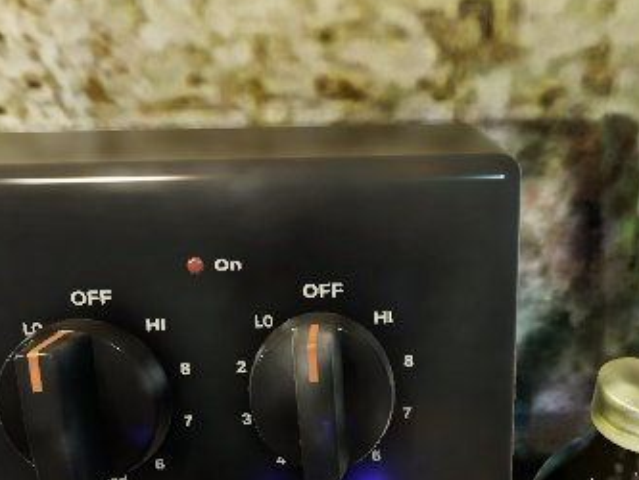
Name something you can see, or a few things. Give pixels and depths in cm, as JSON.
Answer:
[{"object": "stove knob", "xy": [321, 394], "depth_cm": 16.6}]

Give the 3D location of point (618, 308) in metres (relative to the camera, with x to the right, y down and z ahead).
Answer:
(0.153, 0.035, 0.293)

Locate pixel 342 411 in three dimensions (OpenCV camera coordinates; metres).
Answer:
(0.007, 0.053, 0.179)

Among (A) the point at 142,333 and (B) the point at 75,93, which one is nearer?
(A) the point at 142,333

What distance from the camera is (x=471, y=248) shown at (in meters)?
0.189

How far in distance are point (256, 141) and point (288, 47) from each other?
0.050 meters

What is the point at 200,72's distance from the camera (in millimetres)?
247

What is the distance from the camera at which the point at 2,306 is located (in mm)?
195

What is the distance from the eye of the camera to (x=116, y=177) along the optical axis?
0.620 ft

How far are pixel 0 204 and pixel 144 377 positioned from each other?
0.225ft

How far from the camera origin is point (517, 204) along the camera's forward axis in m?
0.188

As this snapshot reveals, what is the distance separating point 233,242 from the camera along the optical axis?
190mm

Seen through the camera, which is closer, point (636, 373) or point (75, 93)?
point (636, 373)

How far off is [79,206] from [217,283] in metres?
0.048

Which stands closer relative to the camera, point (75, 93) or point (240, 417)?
point (240, 417)

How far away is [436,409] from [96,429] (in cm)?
10.8

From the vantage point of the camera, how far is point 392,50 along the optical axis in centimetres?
24.2

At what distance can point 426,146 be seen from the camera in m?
0.201
